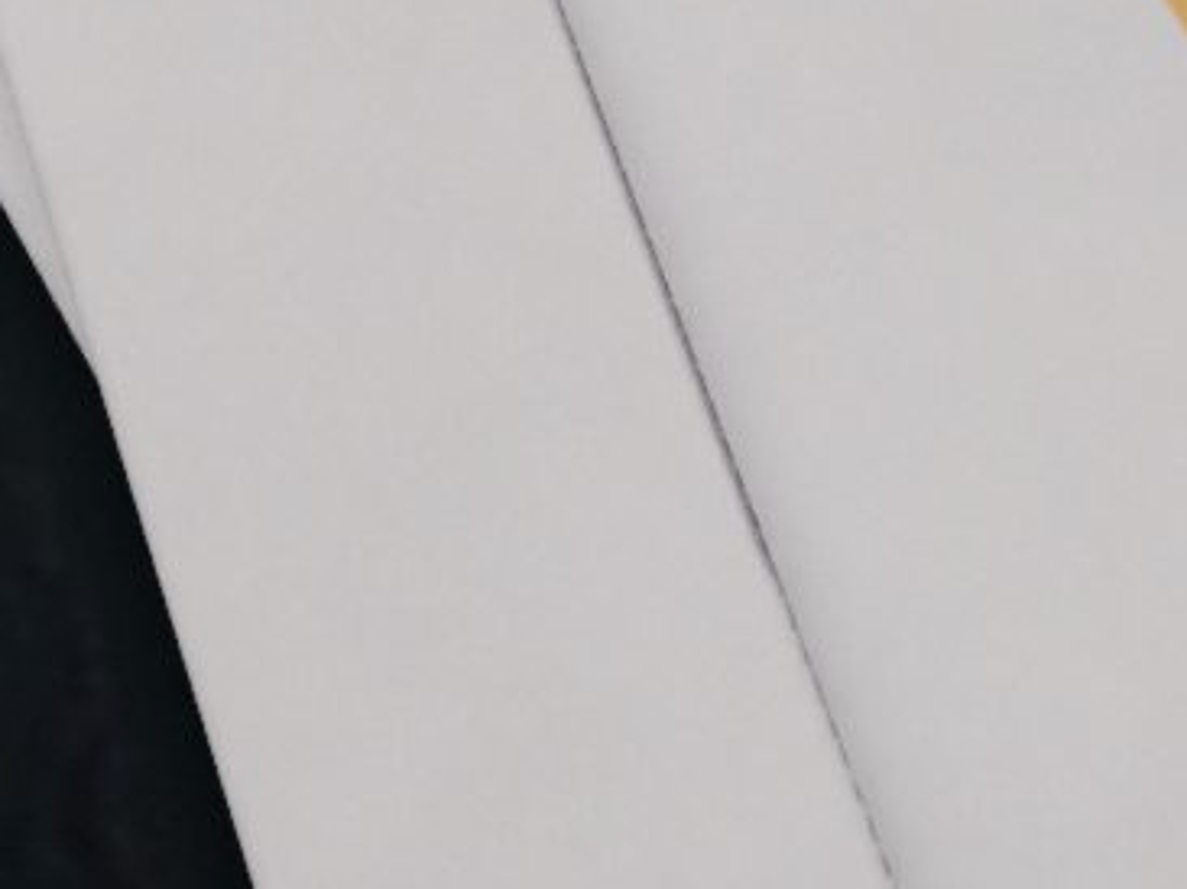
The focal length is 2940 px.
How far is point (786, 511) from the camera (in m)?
0.358
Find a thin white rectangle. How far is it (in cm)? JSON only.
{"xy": [374, 34], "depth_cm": 37.2}
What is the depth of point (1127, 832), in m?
0.346
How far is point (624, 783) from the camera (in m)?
0.345
